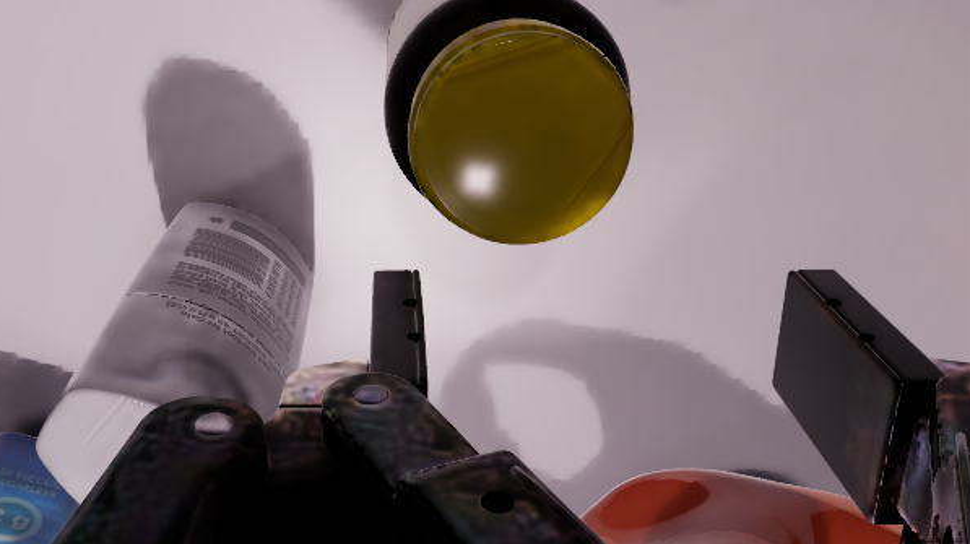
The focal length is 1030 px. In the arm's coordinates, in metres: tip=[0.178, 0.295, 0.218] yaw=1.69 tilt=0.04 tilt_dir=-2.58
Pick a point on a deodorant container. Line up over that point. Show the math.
Deodorant container: pixel (259, 283)
Spot straight below the gripper: (509, 132)
Gap right in the picture ≈ -0.067 m
Gap up in the picture ≈ -0.028 m
Picture right, in the arm's axes = (cos(yaw), sin(yaw)) = (cos(1.69), sin(1.69)) = (-0.119, 0.993)
Picture up, in the arm's axes = (-sin(yaw), cos(yaw)) = (-0.993, -0.119)
Move = gap right · picture right + gap up · picture up = -0.067 · (-0.119, 0.993) + (-0.028) · (-0.993, -0.119) = (0.036, -0.063) m
New position = tip + move = (0.178, 0.295) + (0.036, -0.063) = (0.214, 0.232) m
Distance to move = √(0.036² + (-0.063)²) = 0.073 m
Lined up already (within 0.02 m)? 0.073 ≥ 0.02, so no
